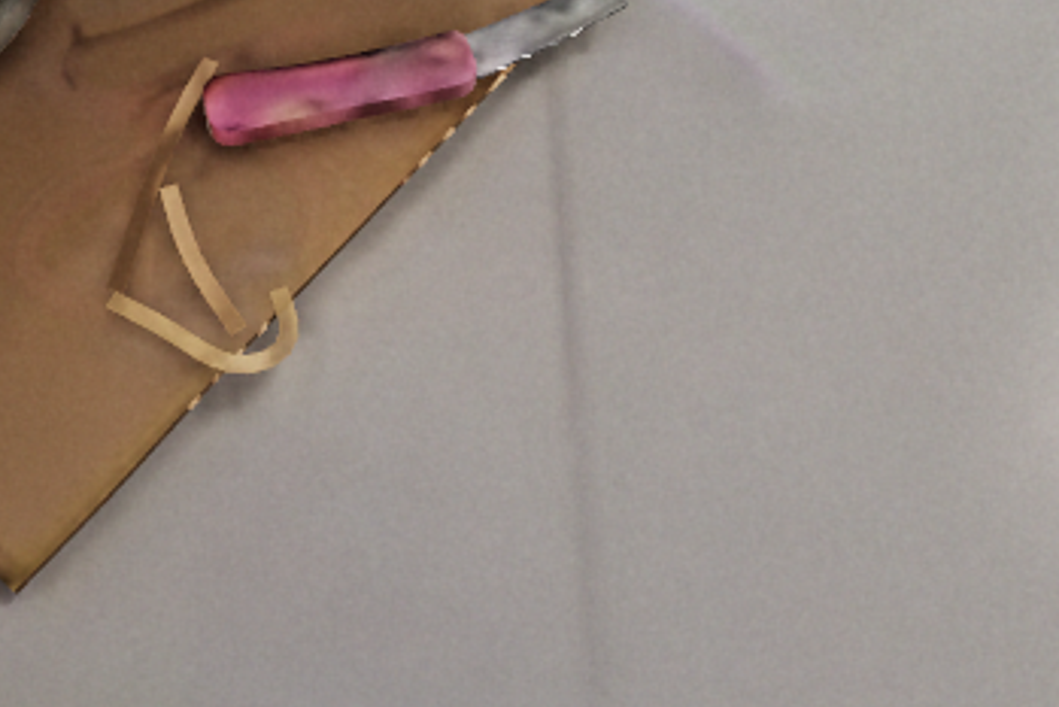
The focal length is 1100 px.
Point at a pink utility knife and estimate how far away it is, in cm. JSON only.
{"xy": [323, 95], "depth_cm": 27.6}
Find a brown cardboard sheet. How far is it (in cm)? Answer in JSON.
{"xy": [7, 338], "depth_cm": 26.3}
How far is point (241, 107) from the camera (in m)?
0.28
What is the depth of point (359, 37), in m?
0.29
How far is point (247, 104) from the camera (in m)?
0.28
